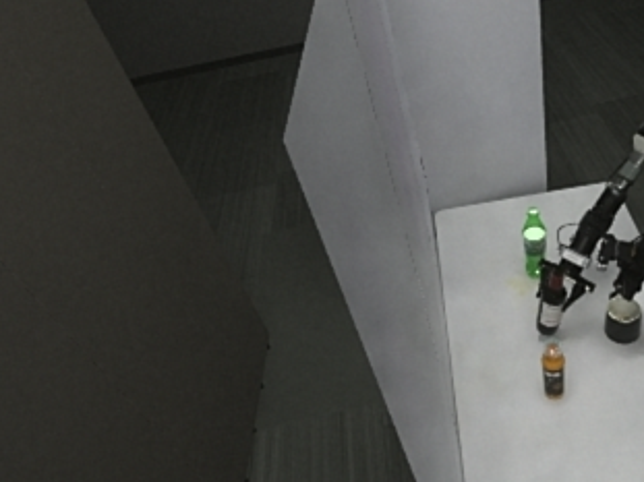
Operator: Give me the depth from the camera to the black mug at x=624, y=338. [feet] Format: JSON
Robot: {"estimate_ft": 4.4}
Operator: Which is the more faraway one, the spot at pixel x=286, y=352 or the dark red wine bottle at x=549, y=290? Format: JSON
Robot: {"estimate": "spot at pixel x=286, y=352"}
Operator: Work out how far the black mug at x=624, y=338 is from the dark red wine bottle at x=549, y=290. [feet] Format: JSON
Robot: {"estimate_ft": 0.8}
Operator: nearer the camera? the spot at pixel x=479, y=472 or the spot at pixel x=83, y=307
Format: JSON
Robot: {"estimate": "spot at pixel x=479, y=472"}
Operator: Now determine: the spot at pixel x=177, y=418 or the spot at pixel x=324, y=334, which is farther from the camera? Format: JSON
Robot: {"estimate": "spot at pixel x=324, y=334"}
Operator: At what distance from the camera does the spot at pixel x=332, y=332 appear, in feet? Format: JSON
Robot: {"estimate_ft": 8.8}
